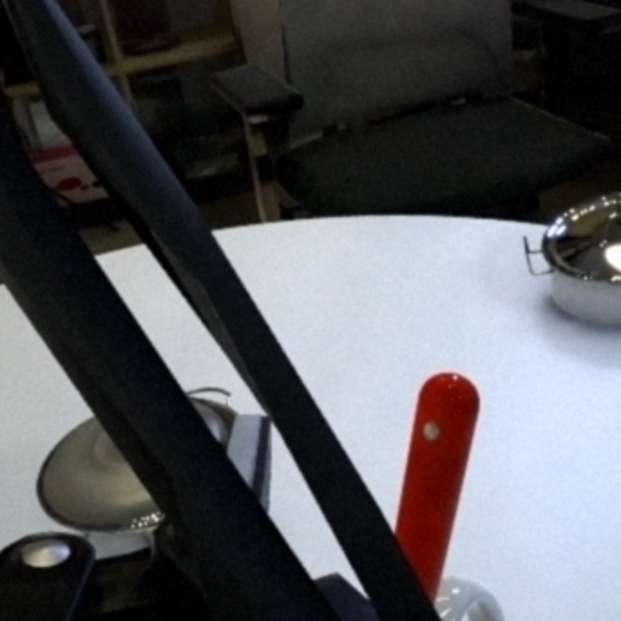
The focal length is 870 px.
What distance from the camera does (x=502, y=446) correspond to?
0.486 m

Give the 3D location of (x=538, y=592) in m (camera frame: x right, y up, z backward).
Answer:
(0.105, -0.129, -0.398)

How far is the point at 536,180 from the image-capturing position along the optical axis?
1.318m

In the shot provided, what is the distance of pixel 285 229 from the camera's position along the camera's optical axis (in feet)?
2.523

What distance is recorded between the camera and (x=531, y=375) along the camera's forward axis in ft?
1.757

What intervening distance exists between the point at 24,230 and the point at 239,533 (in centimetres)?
1.9

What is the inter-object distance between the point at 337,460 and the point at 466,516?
0.422 m

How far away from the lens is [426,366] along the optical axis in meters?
0.561

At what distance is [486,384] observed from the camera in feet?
1.755

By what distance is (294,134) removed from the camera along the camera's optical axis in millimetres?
1518

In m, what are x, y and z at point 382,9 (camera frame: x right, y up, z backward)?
(0.127, 0.522, -1.495)

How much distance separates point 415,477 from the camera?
0.249 meters

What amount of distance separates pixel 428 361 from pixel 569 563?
18.4cm

